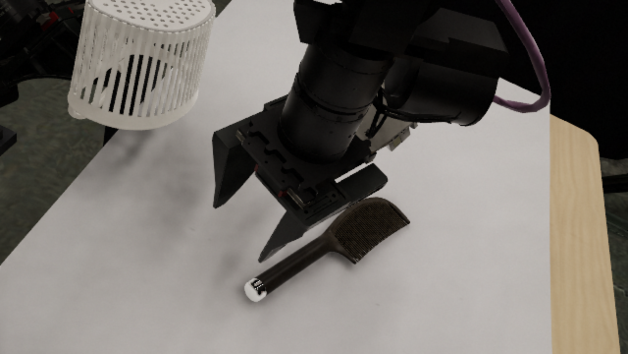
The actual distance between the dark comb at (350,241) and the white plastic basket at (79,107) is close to 11.2 inches.
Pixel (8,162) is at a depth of 51.2 inches.
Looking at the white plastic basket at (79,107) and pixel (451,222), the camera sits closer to the white plastic basket at (79,107).
